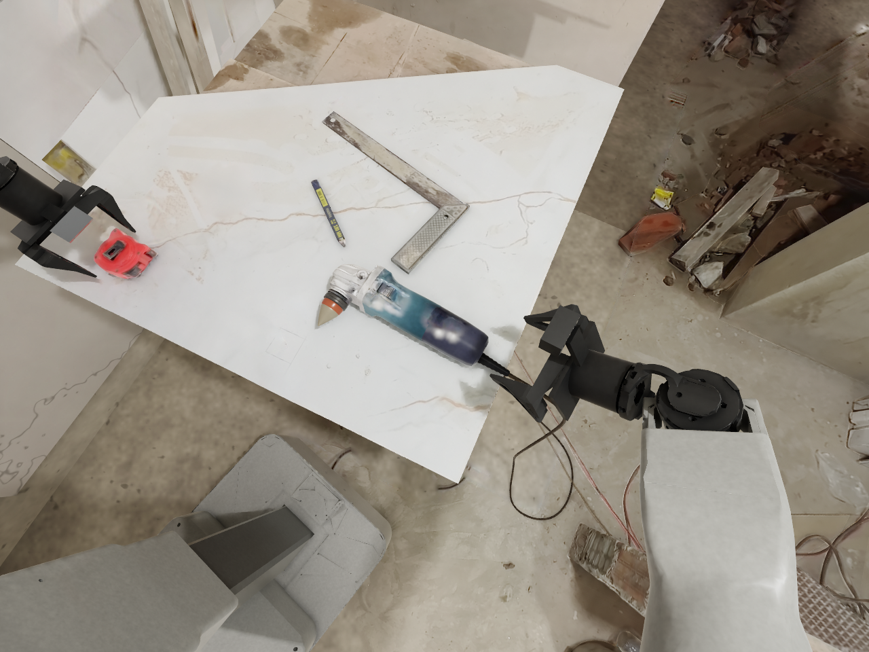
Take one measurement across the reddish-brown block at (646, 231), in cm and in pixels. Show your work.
Physical span ~ 26.4 cm
Edges: (621, 247), (677, 214)
Span in the image = sqrt((677 - 621)**2 + (247 - 214)**2) = 65 px
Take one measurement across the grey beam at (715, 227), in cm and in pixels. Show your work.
Physical span ~ 53.6 cm
Edges: (676, 266), (775, 169)
Span in the image = sqrt((775 - 676)**2 + (266 - 169)**2) = 139 px
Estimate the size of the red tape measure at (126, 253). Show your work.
Physical span ~ 6.7 cm
Edges: (113, 275), (135, 239)
Span in the image = sqrt((135 - 113)**2 + (275 - 239)**2) = 42 px
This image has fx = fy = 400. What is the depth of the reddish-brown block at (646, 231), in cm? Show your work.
Distance from the camera = focal length * physical span / span in the image = 400 * 26.4 / 65 = 162.5 cm
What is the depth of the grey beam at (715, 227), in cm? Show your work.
Distance from the camera = focal length * physical span / span in the image = 400 * 53.6 / 139 = 154.2 cm
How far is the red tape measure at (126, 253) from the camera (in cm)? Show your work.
Distance from the camera = focal length * physical span / span in the image = 400 * 6.7 / 42 = 63.8 cm
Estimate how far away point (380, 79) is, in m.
0.82
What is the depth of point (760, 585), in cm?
25.0
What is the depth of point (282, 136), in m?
0.78
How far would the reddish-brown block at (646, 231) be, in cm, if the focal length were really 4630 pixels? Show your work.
Distance from the camera = focal length * physical span / span in the image = 4630 * 26.4 / 65 = 1880.5 cm
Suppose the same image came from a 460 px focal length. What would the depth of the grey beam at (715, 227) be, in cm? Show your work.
Distance from the camera = focal length * physical span / span in the image = 460 * 53.6 / 139 = 177.4 cm
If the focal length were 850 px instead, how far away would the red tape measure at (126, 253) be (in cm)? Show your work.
Distance from the camera = focal length * physical span / span in the image = 850 * 6.7 / 42 = 135.6 cm
